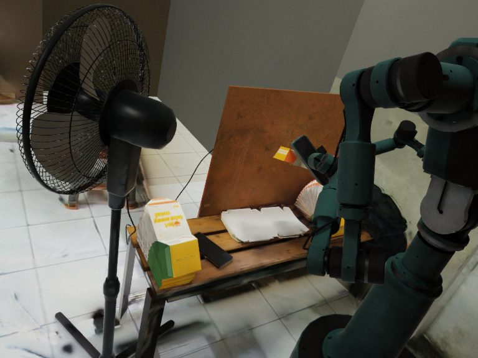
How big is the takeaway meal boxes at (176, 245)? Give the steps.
Real span: about 23.8 cm
Opposite edges: (166, 198), (183, 274)
Span in pixels = sqrt((183 - 166)^2 + (274 - 198)^2) = 78 px
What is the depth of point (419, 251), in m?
0.988
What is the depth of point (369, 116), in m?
0.689
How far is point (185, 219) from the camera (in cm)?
112.9
